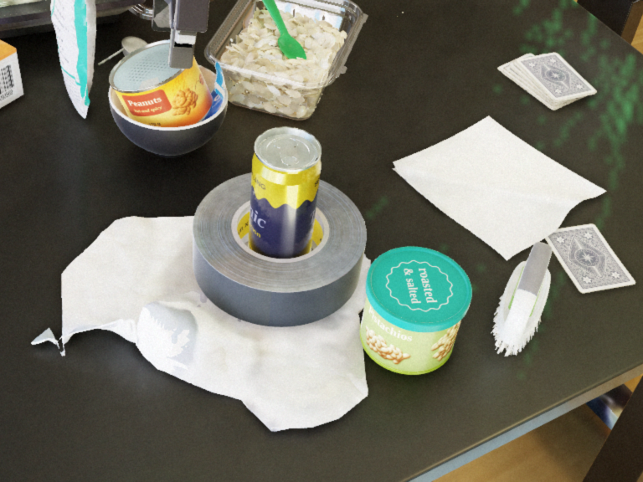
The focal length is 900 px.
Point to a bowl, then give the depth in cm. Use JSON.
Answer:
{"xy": [175, 139], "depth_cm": 87.8}

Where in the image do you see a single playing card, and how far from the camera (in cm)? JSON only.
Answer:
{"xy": [588, 276], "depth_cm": 87.2}

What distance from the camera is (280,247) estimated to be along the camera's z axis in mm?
782

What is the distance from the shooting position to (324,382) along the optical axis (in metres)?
0.754

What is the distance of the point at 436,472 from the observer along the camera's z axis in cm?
72.0

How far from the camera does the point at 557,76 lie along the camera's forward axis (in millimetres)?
1099

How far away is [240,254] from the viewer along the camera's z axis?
784 mm

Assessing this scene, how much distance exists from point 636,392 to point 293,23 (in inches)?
26.22

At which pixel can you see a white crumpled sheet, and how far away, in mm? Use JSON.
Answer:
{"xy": [288, 365], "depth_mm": 764}

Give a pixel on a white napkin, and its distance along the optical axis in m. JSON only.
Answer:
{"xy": [531, 200], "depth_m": 0.927}

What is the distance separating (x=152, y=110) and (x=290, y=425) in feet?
1.117

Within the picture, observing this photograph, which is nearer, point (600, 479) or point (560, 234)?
point (560, 234)

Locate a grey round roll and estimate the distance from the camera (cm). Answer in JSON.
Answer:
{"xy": [270, 302], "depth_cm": 76.8}

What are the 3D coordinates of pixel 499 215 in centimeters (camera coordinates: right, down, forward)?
(18.2, -2.6, 91.8)

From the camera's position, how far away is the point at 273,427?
2.343 feet

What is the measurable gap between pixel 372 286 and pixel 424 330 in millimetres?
57

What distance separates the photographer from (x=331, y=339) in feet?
2.591

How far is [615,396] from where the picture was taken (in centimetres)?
165.6

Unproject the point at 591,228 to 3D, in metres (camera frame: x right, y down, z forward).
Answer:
(0.279, -0.013, 0.923)

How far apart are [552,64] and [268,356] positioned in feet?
1.901

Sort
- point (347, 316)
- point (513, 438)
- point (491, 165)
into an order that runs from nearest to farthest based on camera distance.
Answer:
point (513, 438)
point (347, 316)
point (491, 165)

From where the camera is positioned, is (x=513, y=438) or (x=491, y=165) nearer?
(x=513, y=438)
